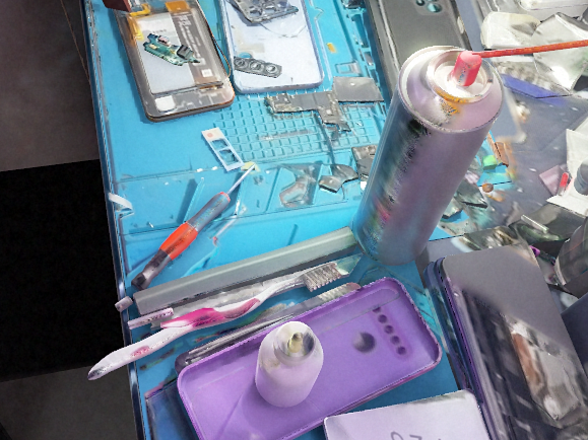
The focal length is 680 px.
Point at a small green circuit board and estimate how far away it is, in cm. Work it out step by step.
Position in the image: (186, 55)
Endpoints: (150, 41), (195, 62)
Span in the image = sqrt((195 - 150)^2 + (62 - 41)^2) = 50 px
Real span ≈ 4.2 cm
Distance from the camera = focal length * real span / span in the image = 680 * 4.2 / 50 = 57.1 cm
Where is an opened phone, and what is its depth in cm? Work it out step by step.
Position in the image: (155, 0)
Endpoints: (126, 54), (210, 28)
Span in the image = sqrt((210 - 126)^2 + (54 - 28)^2) = 88 px
Real span ≈ 7.5 cm
Distance from the camera = focal length * real span / span in the image = 680 * 7.5 / 88 = 58.0 cm
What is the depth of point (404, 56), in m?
0.583
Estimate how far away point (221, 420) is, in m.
0.427
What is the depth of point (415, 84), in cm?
35.9
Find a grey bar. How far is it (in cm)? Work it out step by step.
Position in the image: (248, 281)
Endpoints: (139, 313), (356, 241)
Span in the image = sqrt((356 - 139)^2 + (313 - 241)^2) = 229 px
Real span ≈ 16.1 cm
Distance from the camera = focal length * real span / span in the image = 680 * 16.1 / 229 = 47.8 cm
